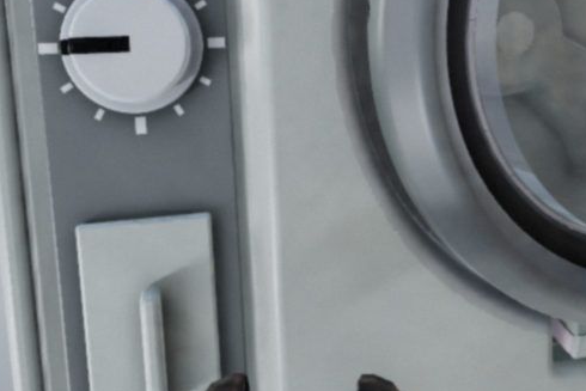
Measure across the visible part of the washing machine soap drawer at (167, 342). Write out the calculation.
True size ~ 4.9 cm
Edge pixels: (86, 350), (218, 338)
Apparent size = sqrt((218 - 86)**2 + (350 - 338)**2) = 133 px
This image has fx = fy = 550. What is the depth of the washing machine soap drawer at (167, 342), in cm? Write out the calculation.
Depth = focal length * true size / apparent size = 550 * 4.9 / 133 = 20.3 cm
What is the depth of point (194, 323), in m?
0.21
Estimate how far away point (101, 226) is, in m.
0.20
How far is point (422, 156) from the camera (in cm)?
19.5
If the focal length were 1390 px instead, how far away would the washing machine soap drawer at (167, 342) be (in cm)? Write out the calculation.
Depth = focal length * true size / apparent size = 1390 * 4.9 / 133 = 51.2 cm
